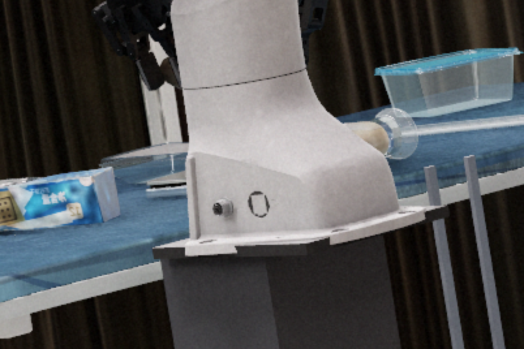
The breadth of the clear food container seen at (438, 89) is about 0.05 m.
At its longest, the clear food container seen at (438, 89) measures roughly 0.14 m.
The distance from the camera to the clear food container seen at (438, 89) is 4.47 m.
